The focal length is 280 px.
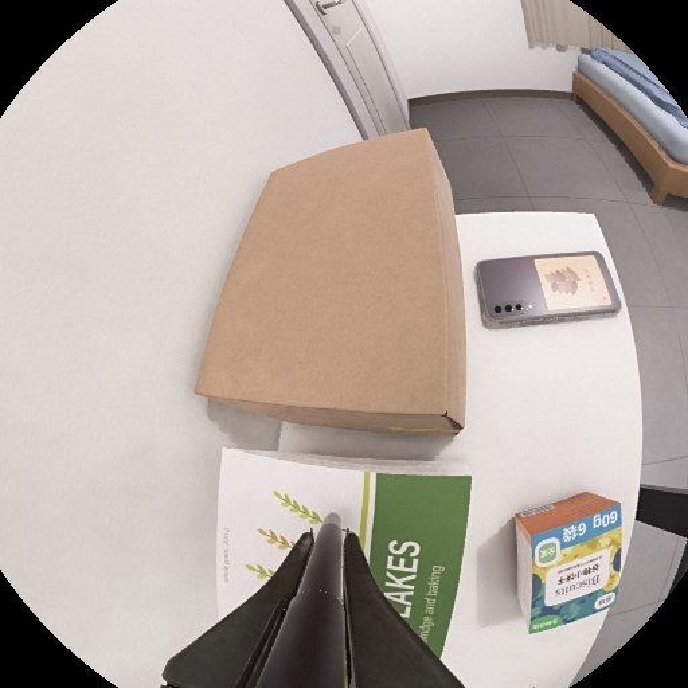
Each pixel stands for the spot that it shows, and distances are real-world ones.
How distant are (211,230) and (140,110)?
0.450ft

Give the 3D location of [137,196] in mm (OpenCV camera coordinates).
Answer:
(-156, -112, 154)

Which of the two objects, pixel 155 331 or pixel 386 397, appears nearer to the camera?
pixel 386 397

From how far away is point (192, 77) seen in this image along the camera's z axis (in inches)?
6.51

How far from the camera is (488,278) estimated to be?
0.887ft

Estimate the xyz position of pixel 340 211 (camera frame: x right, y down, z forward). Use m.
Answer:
(-0.003, -0.101, 0.200)

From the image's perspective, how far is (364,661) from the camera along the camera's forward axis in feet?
0.097

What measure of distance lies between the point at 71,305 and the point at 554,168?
71.01 inches

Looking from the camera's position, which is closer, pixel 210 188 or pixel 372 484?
pixel 372 484

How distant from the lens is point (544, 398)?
0.218 metres

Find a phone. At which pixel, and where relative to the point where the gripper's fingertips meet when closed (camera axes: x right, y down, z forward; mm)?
[590,293], offset (264, -130, 123)

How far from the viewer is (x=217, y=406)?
0.238 meters

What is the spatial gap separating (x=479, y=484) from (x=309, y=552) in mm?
205

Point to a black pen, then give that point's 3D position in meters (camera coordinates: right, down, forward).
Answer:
(313, 642), at (-0.004, 0.041, 0.023)

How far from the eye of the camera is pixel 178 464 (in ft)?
0.629

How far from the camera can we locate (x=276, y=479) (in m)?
0.156

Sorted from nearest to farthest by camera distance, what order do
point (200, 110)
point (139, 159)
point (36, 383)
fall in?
point (36, 383) → point (139, 159) → point (200, 110)

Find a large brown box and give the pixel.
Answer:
(289, 313)

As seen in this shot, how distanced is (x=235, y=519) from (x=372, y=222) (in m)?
0.224

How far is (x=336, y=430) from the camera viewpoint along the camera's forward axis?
294 millimetres
